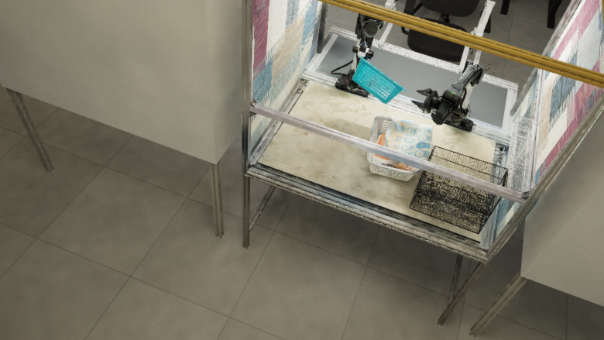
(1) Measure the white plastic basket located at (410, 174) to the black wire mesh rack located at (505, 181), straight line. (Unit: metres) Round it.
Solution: Approx. 0.5 meters.
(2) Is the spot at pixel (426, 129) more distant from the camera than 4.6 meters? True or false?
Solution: False.
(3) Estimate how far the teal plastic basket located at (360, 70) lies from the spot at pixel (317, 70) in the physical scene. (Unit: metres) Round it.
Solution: Approx. 0.7 meters.
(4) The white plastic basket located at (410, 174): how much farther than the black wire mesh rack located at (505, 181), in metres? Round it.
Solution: Approx. 0.4 meters.
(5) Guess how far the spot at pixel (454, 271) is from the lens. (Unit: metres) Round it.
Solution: Approx. 2.7 meters.
